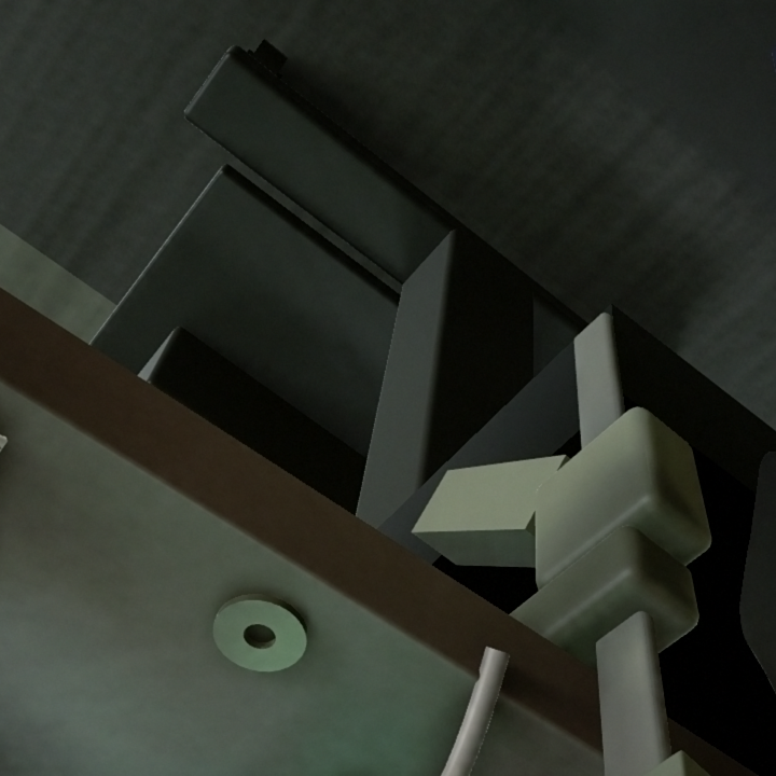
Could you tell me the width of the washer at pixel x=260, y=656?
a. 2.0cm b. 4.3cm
a.
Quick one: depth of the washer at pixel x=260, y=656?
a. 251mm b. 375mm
a.
